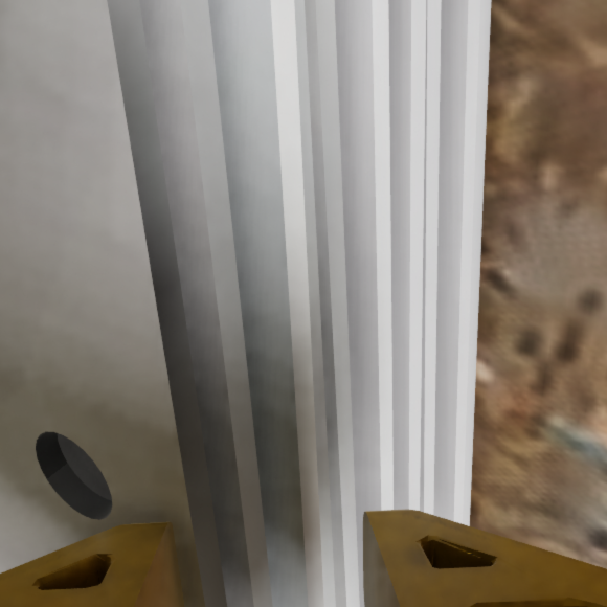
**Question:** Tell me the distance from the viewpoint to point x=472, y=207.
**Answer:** about 12.2 centimeters

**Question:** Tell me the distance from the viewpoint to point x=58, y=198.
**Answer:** about 7.9 centimeters

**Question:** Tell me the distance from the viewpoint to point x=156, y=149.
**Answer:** about 7.3 centimeters

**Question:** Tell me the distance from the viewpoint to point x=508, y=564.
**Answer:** about 7.9 centimeters

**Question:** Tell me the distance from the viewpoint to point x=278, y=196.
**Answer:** about 8.2 centimeters

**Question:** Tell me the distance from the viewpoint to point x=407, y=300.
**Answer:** about 11.5 centimeters

